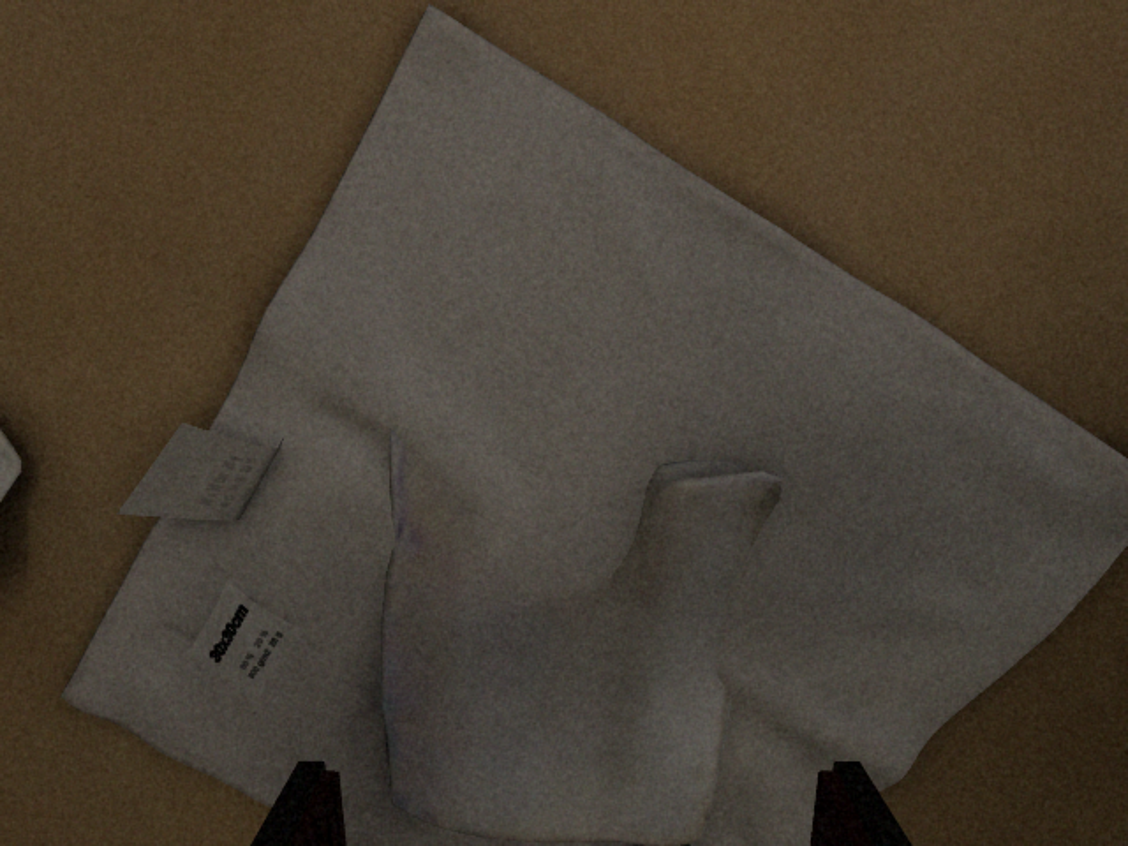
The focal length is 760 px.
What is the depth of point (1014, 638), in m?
0.290
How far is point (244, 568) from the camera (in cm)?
28.6
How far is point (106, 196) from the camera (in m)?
0.254
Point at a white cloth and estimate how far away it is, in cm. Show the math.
Location: (464, 668)
Edge pixels: (380, 628), (715, 659)
Apparent span = sqrt((715 - 380)^2 + (659 - 628)^2) = 336 px
Actual span: about 12.9 cm
Depth = focal length * actual span / apparent span = 760 * 12.9 / 336 = 29.2 cm
